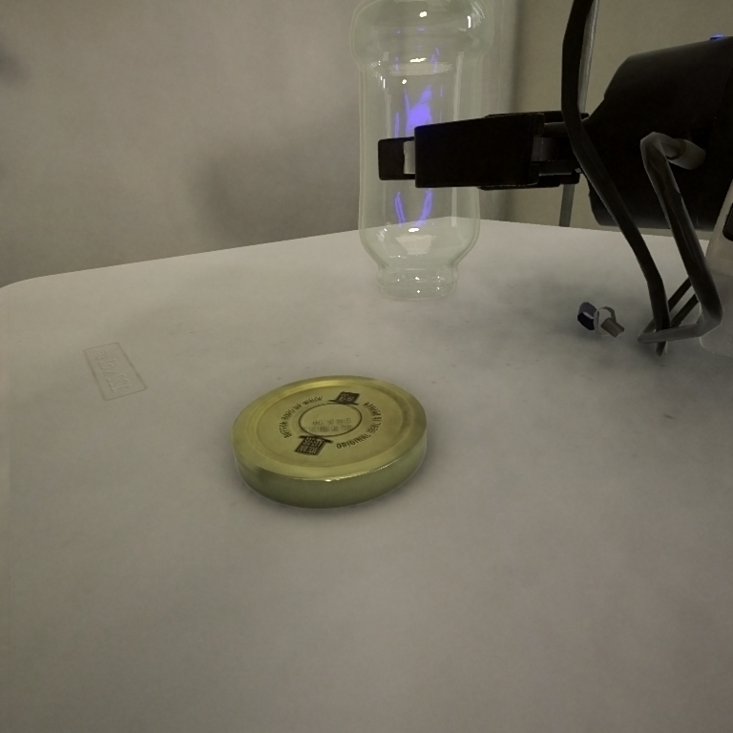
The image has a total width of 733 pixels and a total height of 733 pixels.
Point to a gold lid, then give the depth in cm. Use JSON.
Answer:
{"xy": [296, 457], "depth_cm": 13.2}

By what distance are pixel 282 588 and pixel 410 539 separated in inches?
1.34

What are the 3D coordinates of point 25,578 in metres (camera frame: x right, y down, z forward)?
(-0.084, 0.052, 0.109)

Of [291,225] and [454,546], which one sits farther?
[291,225]

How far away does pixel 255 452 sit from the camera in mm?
133

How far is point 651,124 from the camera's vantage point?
0.176 metres

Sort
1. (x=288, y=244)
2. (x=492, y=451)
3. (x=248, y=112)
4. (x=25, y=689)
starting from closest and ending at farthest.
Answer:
(x=25, y=689)
(x=492, y=451)
(x=288, y=244)
(x=248, y=112)

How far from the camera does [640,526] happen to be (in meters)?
0.116

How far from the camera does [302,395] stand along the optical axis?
0.167 m

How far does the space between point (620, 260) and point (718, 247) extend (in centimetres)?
27.8

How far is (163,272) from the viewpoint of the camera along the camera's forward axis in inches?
16.65

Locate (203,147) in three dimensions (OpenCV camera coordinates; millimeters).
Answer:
(-245, -330, 667)

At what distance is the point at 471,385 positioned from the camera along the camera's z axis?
191mm

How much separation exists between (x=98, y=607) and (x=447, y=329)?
7.90 inches

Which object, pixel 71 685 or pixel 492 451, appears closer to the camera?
pixel 71 685

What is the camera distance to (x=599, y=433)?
0.506 ft

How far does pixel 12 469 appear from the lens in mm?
150

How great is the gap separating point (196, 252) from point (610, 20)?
2.805 ft
